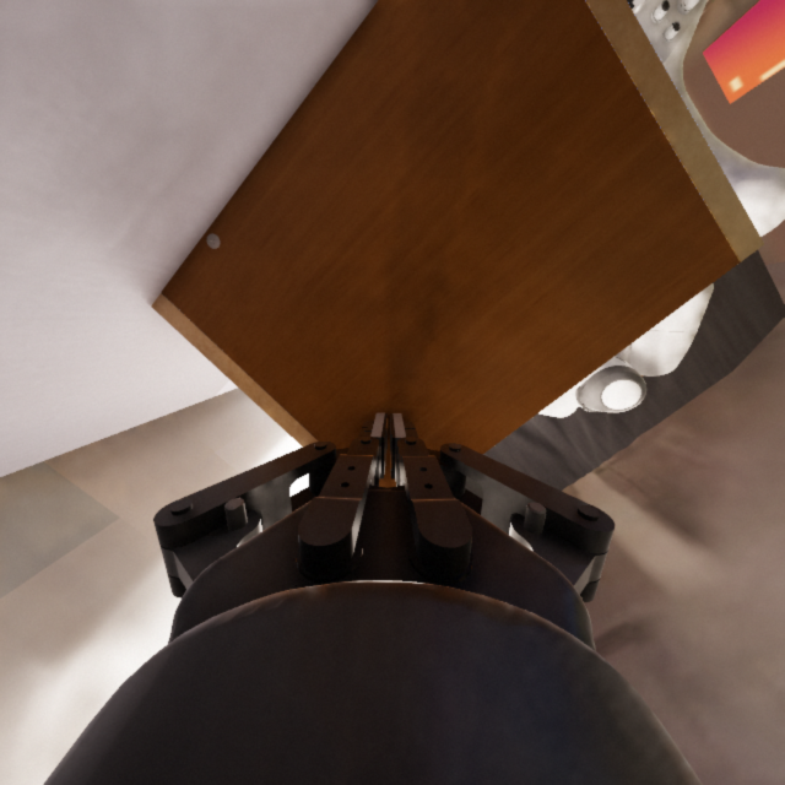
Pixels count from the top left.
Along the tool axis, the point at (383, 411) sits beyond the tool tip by 0.5 inches.
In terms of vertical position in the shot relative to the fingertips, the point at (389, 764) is further down.
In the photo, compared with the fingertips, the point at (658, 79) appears higher.
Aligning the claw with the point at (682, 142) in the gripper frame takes 5.4 inches right and 5.7 inches up.
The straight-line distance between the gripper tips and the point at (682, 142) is 7.8 inches.
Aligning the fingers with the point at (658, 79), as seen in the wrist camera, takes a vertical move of 6.6 inches up.
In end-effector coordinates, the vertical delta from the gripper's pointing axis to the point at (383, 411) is 0.3 inches up.
